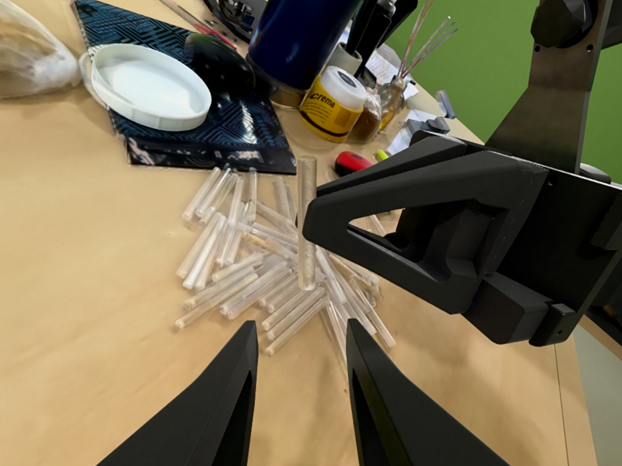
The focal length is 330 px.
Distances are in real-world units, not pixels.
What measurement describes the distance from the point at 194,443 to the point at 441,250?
0.114 metres

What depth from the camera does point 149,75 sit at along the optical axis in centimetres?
32.8

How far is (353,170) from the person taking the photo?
0.409 m

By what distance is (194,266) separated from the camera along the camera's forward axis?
23.2cm

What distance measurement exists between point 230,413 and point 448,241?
102 millimetres

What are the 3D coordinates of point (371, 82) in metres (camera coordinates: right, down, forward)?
(0.114, -0.281, 0.621)

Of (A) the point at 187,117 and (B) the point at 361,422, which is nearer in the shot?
(B) the point at 361,422

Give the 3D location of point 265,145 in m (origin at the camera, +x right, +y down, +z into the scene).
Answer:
(-0.050, -0.097, 0.369)

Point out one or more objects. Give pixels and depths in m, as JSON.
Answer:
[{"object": "thin rod", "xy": [306, 261], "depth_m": 0.127}, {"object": "shallow white disc", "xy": [158, 84], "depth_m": 0.327}, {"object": "yellow cream pot", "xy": [319, 101], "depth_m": 0.442}, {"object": "reed diffuser", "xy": [394, 102], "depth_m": 0.547}]

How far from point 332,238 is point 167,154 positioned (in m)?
0.222

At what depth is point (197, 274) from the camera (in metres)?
0.230

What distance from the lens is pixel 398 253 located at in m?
0.155

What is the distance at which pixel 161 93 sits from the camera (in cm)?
32.1

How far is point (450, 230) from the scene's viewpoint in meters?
0.133

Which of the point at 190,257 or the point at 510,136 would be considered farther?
the point at 190,257

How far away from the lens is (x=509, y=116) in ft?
0.512

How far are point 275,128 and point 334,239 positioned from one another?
31.0 centimetres

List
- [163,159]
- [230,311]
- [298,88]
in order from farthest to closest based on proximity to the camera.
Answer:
1. [298,88]
2. [163,159]
3. [230,311]
